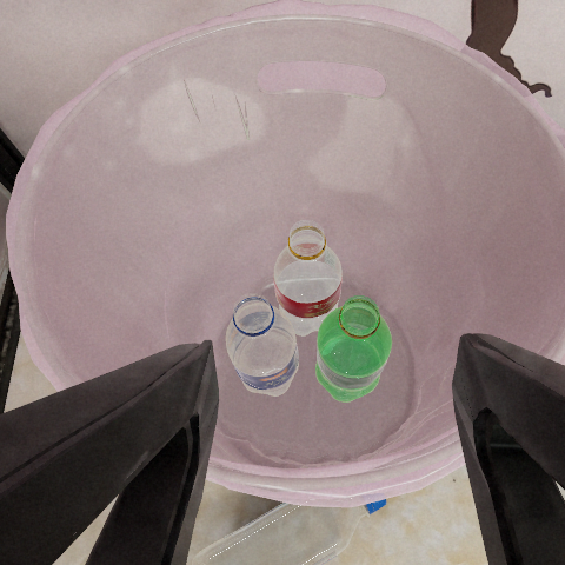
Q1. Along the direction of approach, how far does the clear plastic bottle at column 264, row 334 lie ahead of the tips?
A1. About 21.0 centimeters

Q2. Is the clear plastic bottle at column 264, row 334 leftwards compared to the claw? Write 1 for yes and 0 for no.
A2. 1

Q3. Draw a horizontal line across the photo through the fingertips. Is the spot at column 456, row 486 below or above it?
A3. Below

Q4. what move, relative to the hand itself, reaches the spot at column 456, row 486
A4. 11.7 centimeters right, 30.8 centimeters down and 23.2 centimeters forward

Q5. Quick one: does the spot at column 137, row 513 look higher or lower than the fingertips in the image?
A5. Lower

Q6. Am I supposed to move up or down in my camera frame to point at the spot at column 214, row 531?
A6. Down

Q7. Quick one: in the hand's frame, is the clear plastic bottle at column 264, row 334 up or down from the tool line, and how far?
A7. 12.6 centimeters down

